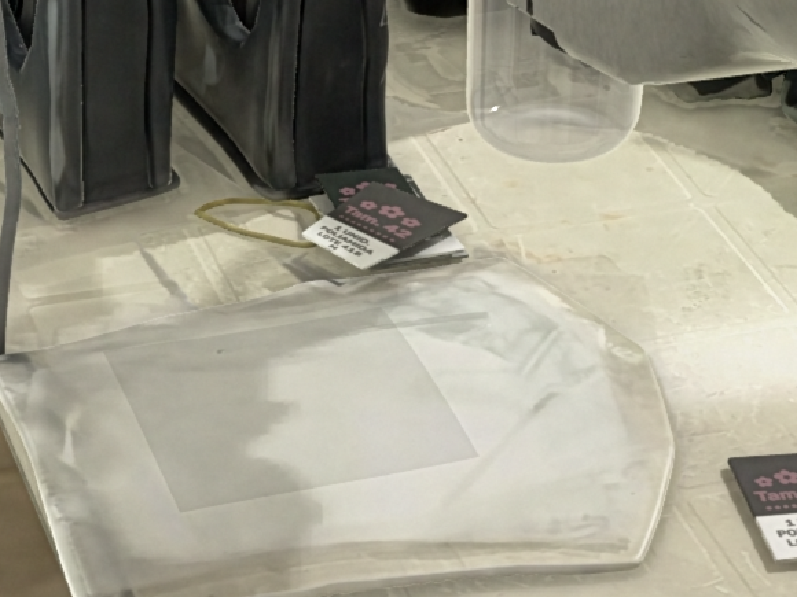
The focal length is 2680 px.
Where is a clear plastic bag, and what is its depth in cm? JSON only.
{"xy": [195, 430], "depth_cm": 104.9}
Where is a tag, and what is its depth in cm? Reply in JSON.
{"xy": [373, 229], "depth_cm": 117.0}
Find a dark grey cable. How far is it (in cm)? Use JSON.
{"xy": [13, 147], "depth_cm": 104.8}
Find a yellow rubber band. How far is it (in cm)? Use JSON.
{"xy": [309, 244], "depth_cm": 119.0}
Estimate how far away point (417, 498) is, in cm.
102.1
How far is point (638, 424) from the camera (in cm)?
106.9
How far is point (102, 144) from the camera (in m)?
1.197
